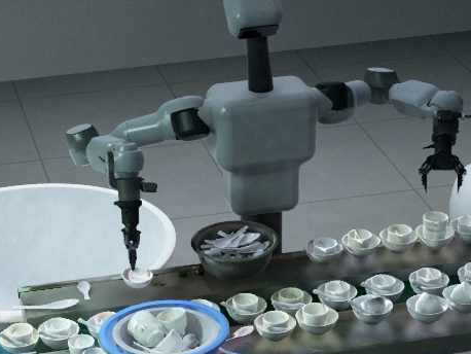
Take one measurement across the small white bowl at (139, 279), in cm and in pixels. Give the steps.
Real size ≈ 8.2 cm
Edges: (122, 277), (151, 277)
Size in pixels = 151 - 122 = 29 px
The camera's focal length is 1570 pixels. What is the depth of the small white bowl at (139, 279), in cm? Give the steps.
Depth = focal length × real size / size in pixels = 1570 × 8.2 / 29 = 443.9 cm
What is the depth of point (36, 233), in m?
5.62
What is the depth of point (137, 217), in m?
4.40
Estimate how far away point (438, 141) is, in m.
4.58
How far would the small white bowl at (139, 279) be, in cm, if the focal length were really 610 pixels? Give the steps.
Depth = focal length × real size / size in pixels = 610 × 8.2 / 29 = 172.5 cm
